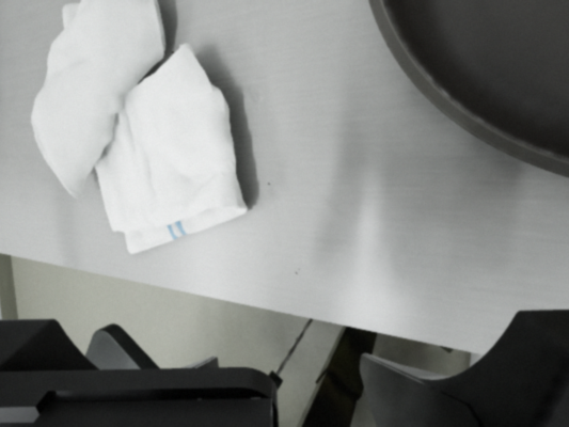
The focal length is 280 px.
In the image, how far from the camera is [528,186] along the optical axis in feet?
0.593

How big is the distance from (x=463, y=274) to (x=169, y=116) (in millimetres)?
264

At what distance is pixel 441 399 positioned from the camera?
74mm

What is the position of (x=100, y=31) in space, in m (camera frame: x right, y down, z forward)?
(-0.160, -0.159, 0.252)

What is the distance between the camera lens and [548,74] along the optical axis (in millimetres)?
168

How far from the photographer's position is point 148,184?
298 millimetres

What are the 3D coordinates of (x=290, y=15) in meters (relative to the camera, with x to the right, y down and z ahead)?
(0.006, -0.163, 0.234)

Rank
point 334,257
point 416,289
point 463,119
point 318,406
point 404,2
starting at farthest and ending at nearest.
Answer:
point 318,406 → point 334,257 → point 416,289 → point 404,2 → point 463,119

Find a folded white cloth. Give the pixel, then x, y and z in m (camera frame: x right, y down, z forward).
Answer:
(151, 180), at (-0.138, -0.034, 0.298)

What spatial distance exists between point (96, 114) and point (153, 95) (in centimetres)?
6.2

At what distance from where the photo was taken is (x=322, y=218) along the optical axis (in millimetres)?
241

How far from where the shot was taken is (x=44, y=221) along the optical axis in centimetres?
42.0

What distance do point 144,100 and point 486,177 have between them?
0.949ft

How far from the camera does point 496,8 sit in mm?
174

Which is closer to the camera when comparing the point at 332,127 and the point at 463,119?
the point at 463,119

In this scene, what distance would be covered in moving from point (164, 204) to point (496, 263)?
28.0cm

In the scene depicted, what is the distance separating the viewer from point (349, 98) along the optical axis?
0.727ft

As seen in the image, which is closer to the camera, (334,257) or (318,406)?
(334,257)
